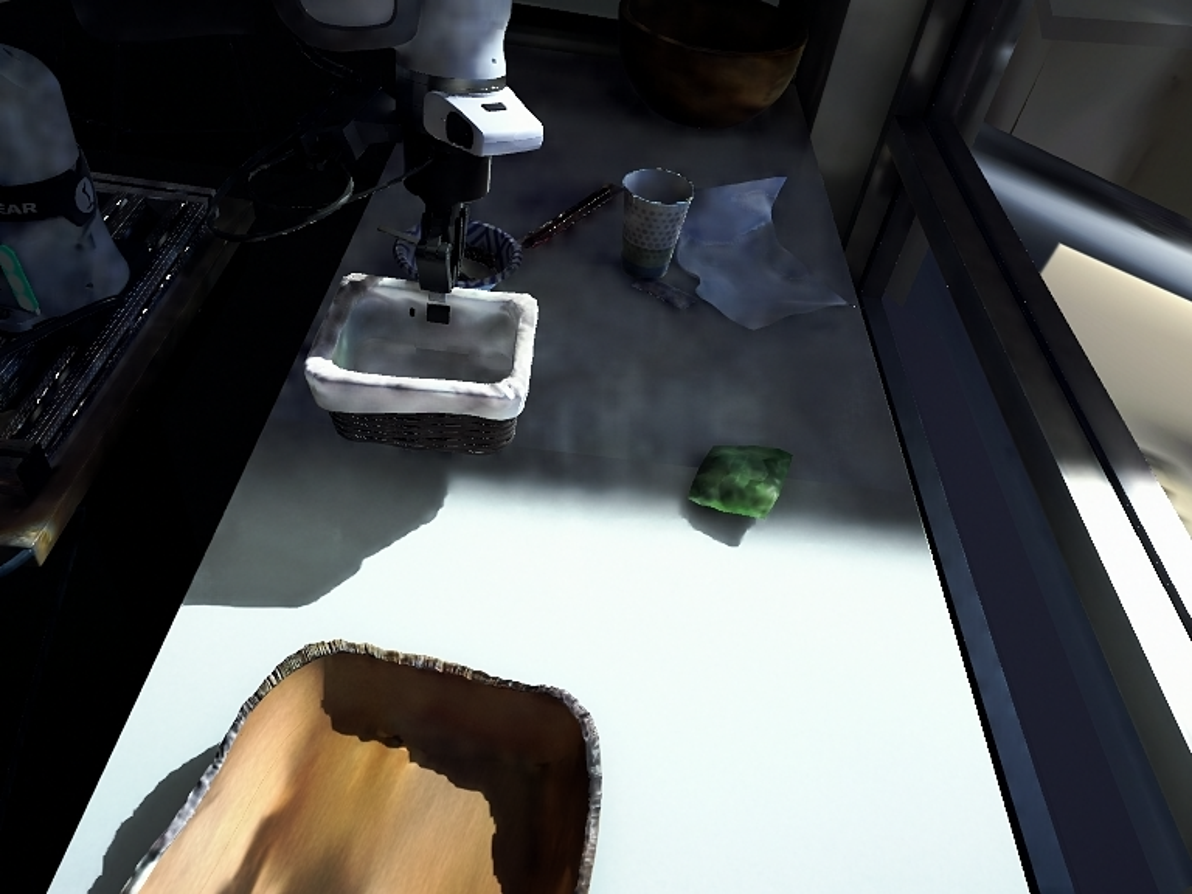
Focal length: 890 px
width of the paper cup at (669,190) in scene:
73 millimetres
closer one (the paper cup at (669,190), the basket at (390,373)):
The basket
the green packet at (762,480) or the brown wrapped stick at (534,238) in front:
The green packet
